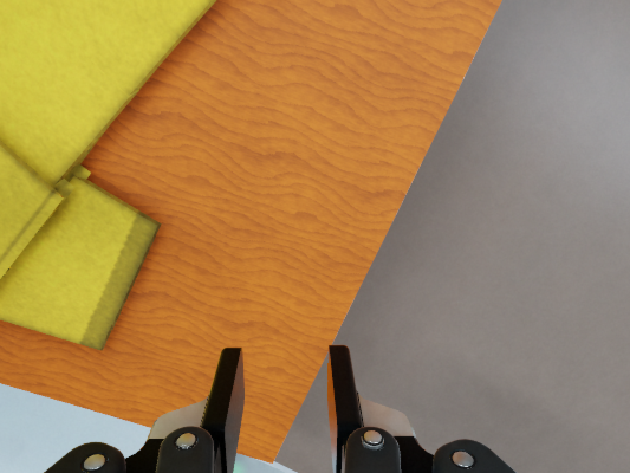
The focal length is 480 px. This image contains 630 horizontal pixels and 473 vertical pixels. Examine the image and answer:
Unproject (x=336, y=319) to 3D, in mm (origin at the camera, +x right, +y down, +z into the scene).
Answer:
(13, 52, 300)

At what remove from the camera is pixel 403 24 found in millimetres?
238

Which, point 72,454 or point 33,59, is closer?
point 72,454

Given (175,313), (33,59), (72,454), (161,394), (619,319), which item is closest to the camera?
(72,454)

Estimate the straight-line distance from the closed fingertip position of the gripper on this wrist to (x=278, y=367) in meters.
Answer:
0.164

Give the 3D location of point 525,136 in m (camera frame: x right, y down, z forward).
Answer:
(0.160, -0.076, 0.370)

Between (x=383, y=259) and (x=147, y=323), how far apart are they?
0.652 feet

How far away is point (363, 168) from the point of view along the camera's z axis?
26.4 cm

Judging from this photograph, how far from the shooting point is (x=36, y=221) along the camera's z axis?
258 millimetres

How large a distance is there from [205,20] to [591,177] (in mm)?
316

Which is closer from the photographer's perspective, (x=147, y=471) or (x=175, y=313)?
(x=147, y=471)

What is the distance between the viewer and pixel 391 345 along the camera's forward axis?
43.9 centimetres

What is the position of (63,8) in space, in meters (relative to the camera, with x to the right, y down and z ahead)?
(-0.119, -0.107, 0.222)

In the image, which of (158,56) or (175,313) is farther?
(175,313)

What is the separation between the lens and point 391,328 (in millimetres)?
432

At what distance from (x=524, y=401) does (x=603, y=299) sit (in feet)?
0.398

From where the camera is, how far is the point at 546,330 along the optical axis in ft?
1.432

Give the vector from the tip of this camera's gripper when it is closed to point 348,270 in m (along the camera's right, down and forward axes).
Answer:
(0.029, -0.023, 0.133)

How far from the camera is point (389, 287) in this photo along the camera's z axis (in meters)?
0.416

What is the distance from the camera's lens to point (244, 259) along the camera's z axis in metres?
0.283

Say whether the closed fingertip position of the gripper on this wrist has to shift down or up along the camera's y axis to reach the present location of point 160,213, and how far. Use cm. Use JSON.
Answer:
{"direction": "up", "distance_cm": 5.7}

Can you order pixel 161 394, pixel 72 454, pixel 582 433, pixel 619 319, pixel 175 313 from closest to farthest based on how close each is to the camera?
pixel 72 454 → pixel 175 313 → pixel 161 394 → pixel 619 319 → pixel 582 433

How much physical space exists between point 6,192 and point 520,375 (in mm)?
438

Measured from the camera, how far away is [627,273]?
0.417 meters

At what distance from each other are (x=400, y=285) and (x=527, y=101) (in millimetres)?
174

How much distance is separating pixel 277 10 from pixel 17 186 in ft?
0.535

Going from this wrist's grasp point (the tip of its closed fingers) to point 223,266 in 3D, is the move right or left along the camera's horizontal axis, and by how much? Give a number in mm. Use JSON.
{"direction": "left", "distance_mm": 45}
